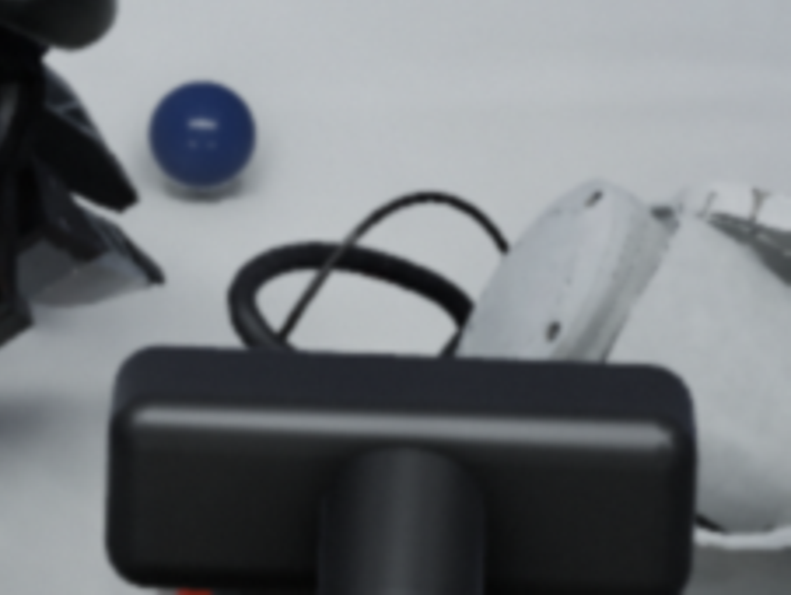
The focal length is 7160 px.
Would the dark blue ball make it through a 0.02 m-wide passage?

No

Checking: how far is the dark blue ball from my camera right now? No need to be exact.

Around 2.3 m

